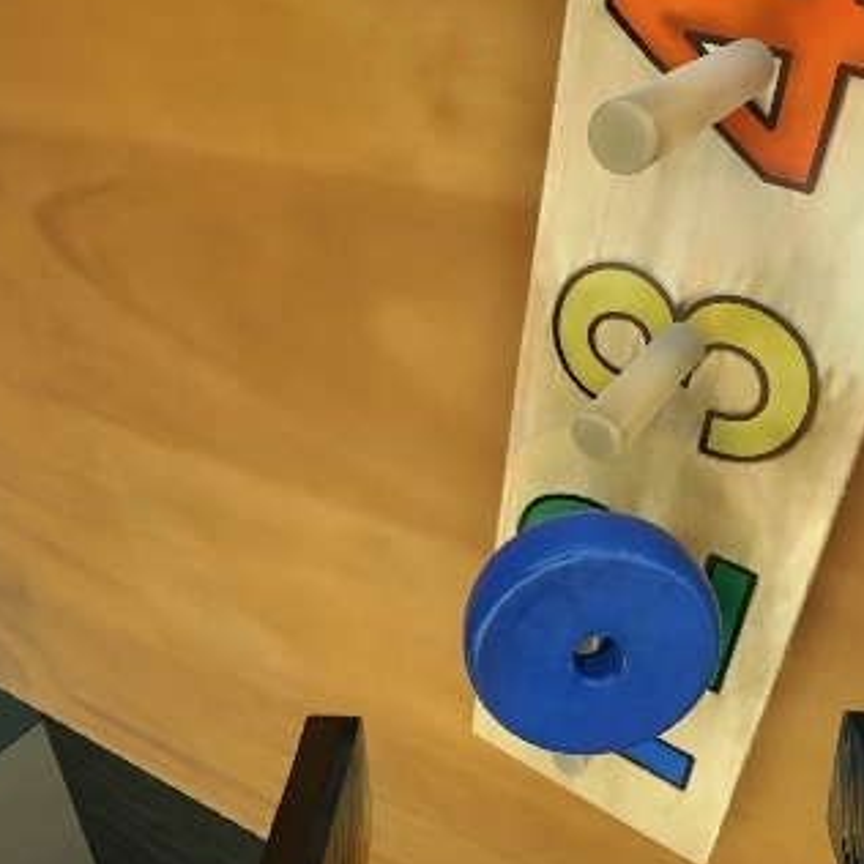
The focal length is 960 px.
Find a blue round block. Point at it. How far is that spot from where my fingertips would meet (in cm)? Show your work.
Where the fingertips would meet: pixel (598, 734), depth ≈ 13.3 cm
Blue round block: pixel (663, 635), depth ≈ 13.9 cm
Forward = object depth - fingertip depth = 13.9 - 13.3 = 0.6 cm
Right of the fingertips ≈ 1.0 cm
Down from the fingertips ≈ -1.2 cm
Distance = √(forward² + right² + down²) = √(0.6² + 1.0² + (-1.2)²) = 1.7 cm
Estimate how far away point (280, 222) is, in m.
0.187
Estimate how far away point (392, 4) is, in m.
0.154
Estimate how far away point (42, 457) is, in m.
0.271
